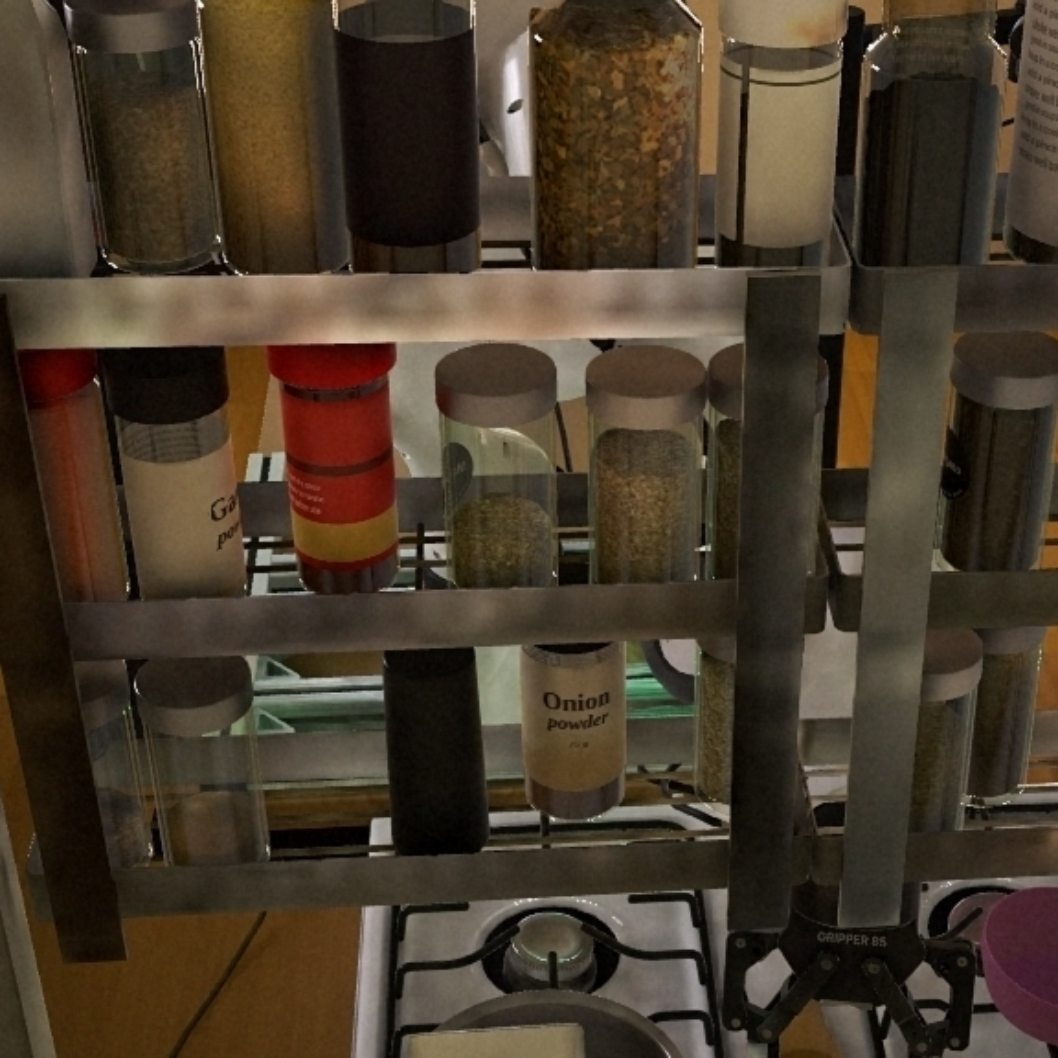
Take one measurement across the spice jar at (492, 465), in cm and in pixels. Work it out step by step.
Actual span: about 4.2 cm
Opposite edges: (440, 467), (556, 463)
Span in pixels = sqrt((556 - 440)^2 + (467 - 463)^2) = 116 px
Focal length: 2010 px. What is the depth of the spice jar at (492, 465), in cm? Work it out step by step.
Depth = focal length * actual span / span in pixels = 2010 * 4.2 / 116 = 72.8 cm
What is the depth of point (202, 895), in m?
0.790
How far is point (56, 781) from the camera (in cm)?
74.9
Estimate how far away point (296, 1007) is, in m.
2.663
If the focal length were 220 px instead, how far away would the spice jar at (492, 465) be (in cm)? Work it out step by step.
Depth = focal length * actual span / span in pixels = 220 * 4.2 / 116 = 8.0 cm
